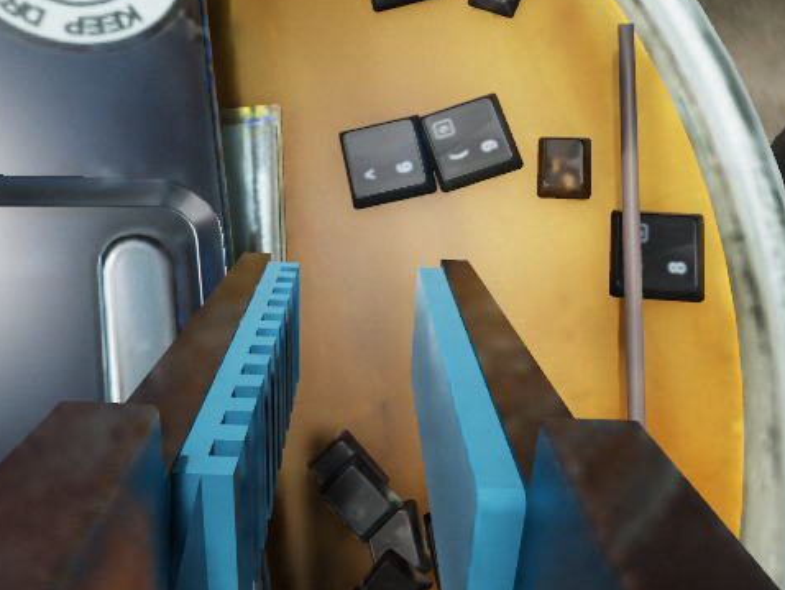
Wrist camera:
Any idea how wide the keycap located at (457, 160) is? 18 millimeters
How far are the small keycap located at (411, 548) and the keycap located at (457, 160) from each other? 78 millimeters
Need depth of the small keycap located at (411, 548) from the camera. 123 millimeters
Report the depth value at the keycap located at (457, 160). 137 millimeters
